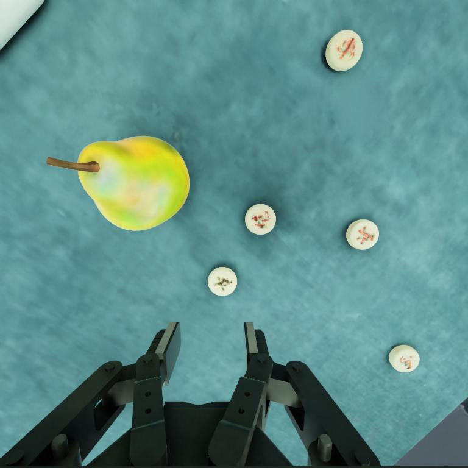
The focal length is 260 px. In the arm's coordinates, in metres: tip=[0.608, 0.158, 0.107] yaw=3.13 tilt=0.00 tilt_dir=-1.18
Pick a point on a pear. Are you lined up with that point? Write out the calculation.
Pear: pixel (150, 196)
Where the gripper would land: (217, 298)
Error right in the picture ≈ -0.039 m
Error up in the picture ≈ 0.099 m
Picture right, in the arm's axes = (cos(yaw), sin(yaw)) = (cos(3.13), sin(3.13)) = (-1.000, 0.012)
Picture up, in the arm's axes = (-sin(yaw), cos(yaw)) = (-0.012, -1.000)
Move = error right × picture right + error up × picture up = -0.039 × (-1.000, 0.012) + 0.099 × (-0.012, -1.000) = (0.038, -0.099) m
Goal = tip + move = (0.608, 0.158) + (0.038, -0.099) = (0.646, 0.059) m
Distance to move = √(0.038² + (-0.099)²) = 0.106 m
Lined up (within 0.02 m)? 0.106 ≥ 0.02, so no
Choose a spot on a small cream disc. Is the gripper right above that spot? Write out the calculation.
Small cream disc: pixel (350, 53)
Where the gripper would land: (217, 298)
Error right in the picture ≈ 0.103 m
Error up in the picture ≈ 0.203 m
Picture right, in the arm's axes = (cos(yaw), sin(yaw)) = (cos(3.13), sin(3.13)) = (-1.000, 0.012)
Picture up, in the arm's axes = (-sin(yaw), cos(yaw)) = (-0.012, -1.000)
Move = error right × picture right + error up × picture up = 0.103 × (-1.000, 0.012) + 0.203 × (-0.012, -1.000) = (-0.105, -0.202) m
Goal = tip + move = (0.608, 0.158) + (-0.105, -0.202) = (0.503, -0.044) m
Distance to move = √((-0.105)² + (-0.202)²) = 0.228 m
Lined up (within 0.02 m)? 0.228 ≥ 0.02, so no
